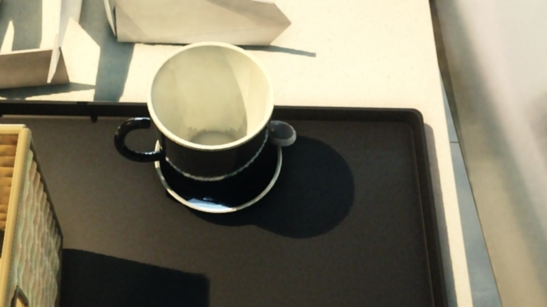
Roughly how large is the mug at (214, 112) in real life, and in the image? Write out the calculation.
Actual size ≈ 10.6 cm
Opposite edges: (194, 43), (236, 183)
Size in the image = √((236 - 194)² + (183 - 43)²) = 146 px
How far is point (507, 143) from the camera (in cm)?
55.8
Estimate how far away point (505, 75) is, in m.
0.553
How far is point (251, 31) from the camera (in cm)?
60.6
